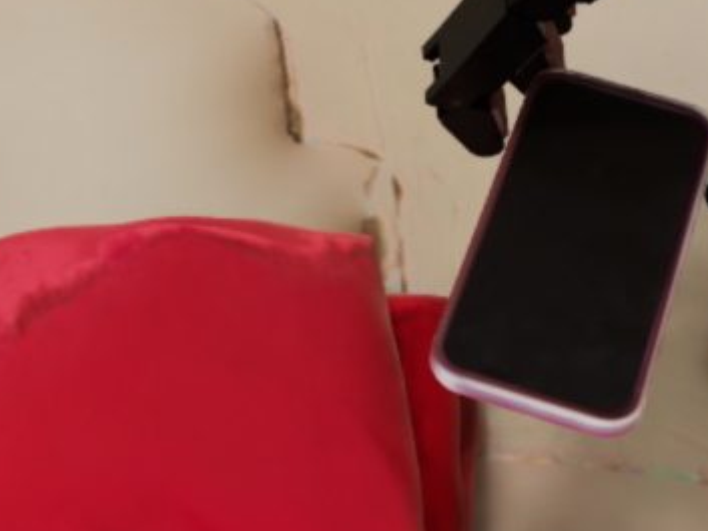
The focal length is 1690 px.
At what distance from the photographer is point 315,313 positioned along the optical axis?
2.135 feet

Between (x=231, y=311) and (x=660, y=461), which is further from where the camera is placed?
(x=660, y=461)

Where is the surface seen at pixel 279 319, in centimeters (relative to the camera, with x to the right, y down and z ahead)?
(-2.9, 2.1, 64.9)

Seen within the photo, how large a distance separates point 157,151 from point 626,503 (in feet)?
1.055

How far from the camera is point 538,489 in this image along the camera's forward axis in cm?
77.8

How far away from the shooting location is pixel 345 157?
2.936ft

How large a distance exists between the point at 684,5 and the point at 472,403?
0.284 m

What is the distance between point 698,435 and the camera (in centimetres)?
78.2

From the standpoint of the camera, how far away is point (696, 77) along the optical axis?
2.927ft

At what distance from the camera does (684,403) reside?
792 millimetres

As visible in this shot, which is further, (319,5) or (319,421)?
(319,5)

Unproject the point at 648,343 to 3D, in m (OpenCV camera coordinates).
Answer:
(0.103, 0.027, 0.589)

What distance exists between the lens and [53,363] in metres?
0.647

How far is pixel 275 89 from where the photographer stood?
3.039 ft

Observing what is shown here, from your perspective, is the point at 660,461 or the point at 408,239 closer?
the point at 660,461

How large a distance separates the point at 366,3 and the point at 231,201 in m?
0.149

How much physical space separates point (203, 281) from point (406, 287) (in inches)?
8.05
